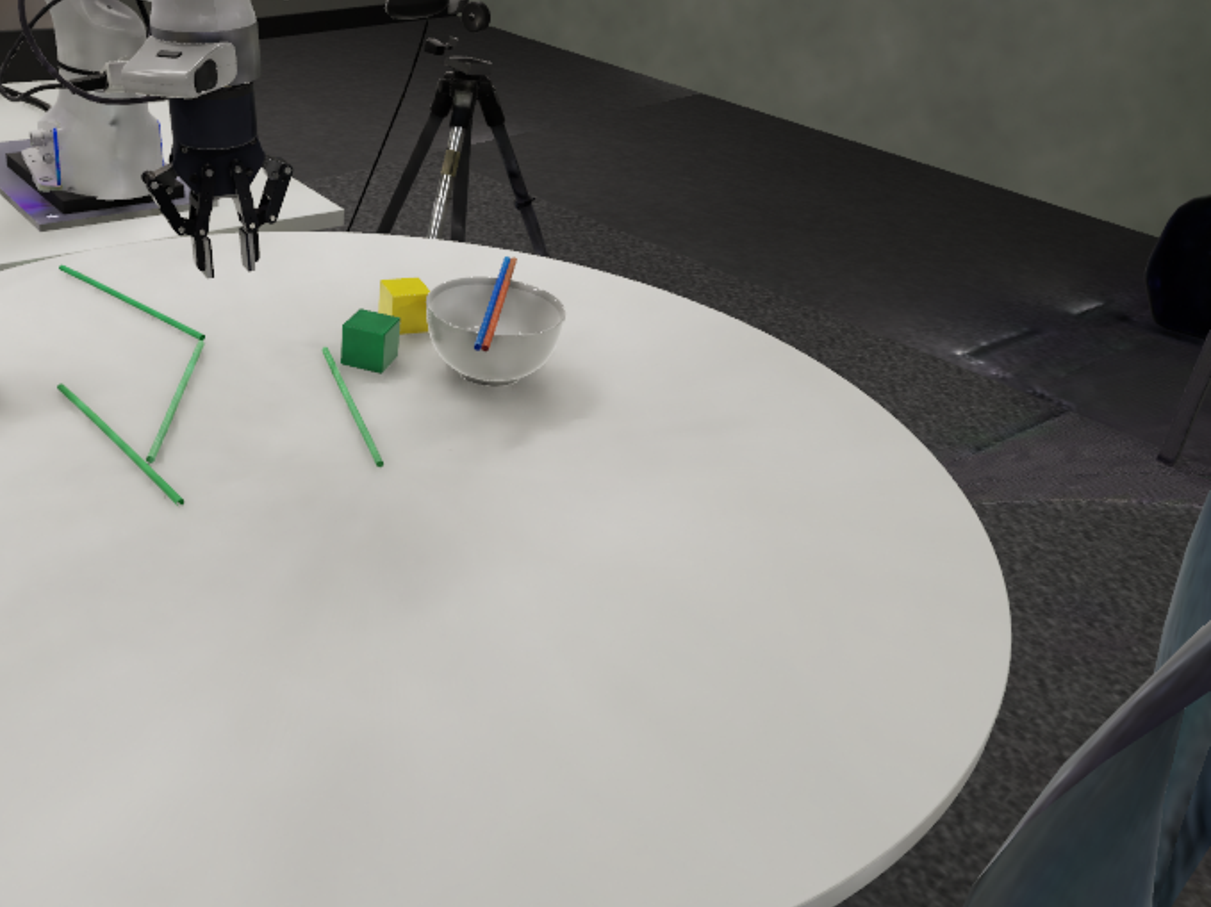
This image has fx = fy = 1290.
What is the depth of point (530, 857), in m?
0.848
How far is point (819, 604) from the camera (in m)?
1.132
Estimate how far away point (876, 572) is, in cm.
118.6
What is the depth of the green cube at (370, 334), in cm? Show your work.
Real span ~ 6.6 cm
Endpoints: (363, 368), (376, 312)
Span in pixels = sqrt((376 - 363)**2 + (368 - 312)**2) = 57 px
Depth = focal length * real span / span in pixels = 1290 * 6.6 / 57 = 149.4 cm
